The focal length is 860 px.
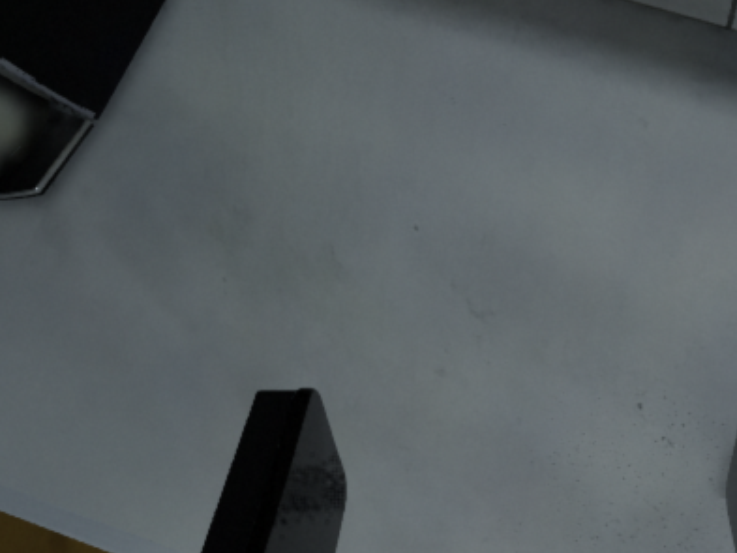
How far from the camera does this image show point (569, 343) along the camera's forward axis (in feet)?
2.35

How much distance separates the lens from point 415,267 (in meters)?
0.78

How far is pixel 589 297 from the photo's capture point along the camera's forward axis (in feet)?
2.38

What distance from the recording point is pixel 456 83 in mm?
826

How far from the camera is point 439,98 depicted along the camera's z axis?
82.5 centimetres

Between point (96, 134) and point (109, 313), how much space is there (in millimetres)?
180

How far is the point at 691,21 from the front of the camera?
2.585ft

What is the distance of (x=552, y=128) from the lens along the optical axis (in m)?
0.79

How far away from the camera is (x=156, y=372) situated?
31.62 inches

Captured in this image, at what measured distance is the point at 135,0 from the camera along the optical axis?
2.927 ft

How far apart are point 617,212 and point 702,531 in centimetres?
28.6

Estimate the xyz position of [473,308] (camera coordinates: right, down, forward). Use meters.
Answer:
(0.095, 0.028, 0.749)

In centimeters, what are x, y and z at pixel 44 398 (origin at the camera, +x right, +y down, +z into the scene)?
(-26.7, 10.9, 82.1)

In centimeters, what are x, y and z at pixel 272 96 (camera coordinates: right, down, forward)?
(-7.9, -16.7, 86.8)
